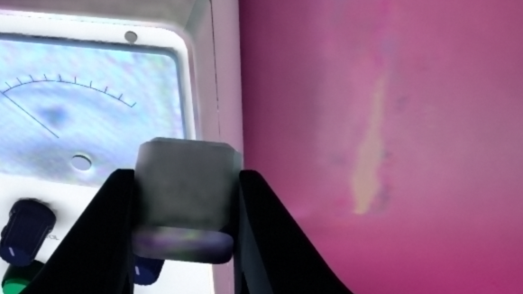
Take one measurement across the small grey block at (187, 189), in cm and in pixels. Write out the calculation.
Real span ≈ 1.8 cm
Edges: (182, 261), (191, 139)
Apparent span = √((191 - 182)² + (261 - 139)²) = 122 px
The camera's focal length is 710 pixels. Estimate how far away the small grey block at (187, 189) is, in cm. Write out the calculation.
Depth = focal length × real span / apparent span = 710 × 1.8 / 122 = 10.5 cm
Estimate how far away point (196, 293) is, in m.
0.249
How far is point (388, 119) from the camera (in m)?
0.272
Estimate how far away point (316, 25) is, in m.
0.250
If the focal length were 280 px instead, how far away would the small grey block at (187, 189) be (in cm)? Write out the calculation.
Depth = focal length × real span / apparent span = 280 × 1.8 / 122 = 4.1 cm
